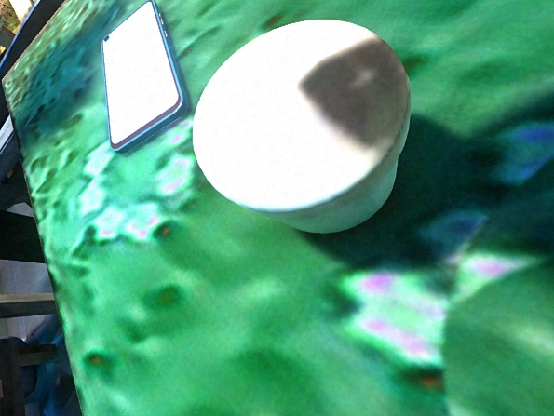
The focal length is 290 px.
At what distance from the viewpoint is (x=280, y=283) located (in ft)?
0.508

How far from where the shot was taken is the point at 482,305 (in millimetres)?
134

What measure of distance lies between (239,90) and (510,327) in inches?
4.84

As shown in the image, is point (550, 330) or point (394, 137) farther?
point (550, 330)

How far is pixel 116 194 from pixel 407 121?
0.197 m

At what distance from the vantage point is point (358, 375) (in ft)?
0.458

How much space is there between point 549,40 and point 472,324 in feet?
0.396

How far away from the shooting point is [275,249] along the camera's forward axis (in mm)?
159

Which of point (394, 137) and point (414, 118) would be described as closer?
point (394, 137)

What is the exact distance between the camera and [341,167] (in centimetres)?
8.9

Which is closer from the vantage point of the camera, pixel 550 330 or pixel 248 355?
pixel 550 330

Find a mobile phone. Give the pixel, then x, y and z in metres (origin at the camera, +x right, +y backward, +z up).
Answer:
(127, 62), at (-0.142, -0.226, 0.137)

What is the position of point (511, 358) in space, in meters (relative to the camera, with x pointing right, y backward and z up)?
(0.070, -0.130, -0.045)

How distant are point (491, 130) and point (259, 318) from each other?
0.130 meters

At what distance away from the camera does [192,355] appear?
0.522 feet

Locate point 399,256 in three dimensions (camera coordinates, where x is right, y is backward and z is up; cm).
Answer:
(4.5, -14.4, -1.7)

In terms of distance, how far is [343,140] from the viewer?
90mm

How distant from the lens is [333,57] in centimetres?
9.7

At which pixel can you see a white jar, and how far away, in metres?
(344,89), 0.093 metres
